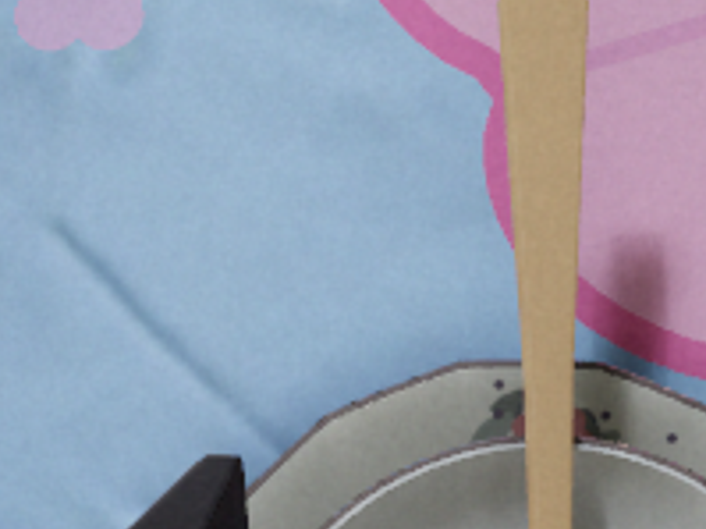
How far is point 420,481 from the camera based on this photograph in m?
0.217

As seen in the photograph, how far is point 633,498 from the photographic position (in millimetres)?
223

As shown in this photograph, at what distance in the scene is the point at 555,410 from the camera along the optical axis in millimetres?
207

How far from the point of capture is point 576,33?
19.5 cm

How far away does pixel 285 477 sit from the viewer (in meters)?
0.239

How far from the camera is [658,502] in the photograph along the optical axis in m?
0.221

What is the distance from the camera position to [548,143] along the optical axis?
19.7 centimetres

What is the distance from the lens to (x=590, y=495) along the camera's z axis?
0.226 m

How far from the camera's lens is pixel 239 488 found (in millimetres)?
115
